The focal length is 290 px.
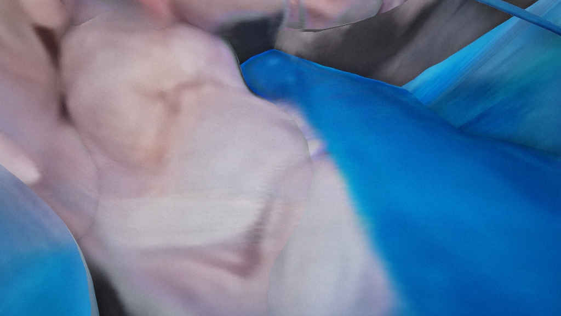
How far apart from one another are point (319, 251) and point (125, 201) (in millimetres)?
87

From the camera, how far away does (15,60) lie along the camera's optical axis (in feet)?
0.464

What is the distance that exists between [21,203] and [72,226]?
0.018 metres

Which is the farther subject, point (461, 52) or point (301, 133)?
point (301, 133)

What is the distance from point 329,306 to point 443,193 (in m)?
0.043

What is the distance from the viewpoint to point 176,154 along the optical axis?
0.474 feet

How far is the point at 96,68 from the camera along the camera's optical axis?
0.163 metres

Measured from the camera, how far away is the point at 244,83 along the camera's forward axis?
0.617 ft

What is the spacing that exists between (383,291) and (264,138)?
0.268 ft

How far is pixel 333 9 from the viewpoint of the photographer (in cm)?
16.7

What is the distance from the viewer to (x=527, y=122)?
0.246 feet

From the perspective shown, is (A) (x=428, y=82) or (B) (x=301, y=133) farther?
(B) (x=301, y=133)

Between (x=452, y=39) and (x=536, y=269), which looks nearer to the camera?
(x=536, y=269)

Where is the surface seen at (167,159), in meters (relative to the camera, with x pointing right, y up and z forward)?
(-0.057, -0.001, 0.145)

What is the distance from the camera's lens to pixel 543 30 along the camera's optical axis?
66 millimetres

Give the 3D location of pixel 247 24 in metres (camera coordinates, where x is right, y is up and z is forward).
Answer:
(-0.019, 0.076, 0.164)

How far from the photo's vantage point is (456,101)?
9.1 centimetres

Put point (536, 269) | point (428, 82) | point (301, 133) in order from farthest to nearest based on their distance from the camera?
point (301, 133)
point (428, 82)
point (536, 269)

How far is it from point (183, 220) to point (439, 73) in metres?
0.108

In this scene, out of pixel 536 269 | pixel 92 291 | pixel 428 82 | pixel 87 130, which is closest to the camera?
pixel 536 269

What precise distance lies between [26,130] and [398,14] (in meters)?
0.166

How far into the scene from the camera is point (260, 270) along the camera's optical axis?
96 millimetres

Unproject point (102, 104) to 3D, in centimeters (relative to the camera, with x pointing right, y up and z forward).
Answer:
(-10.0, 3.0, 16.1)
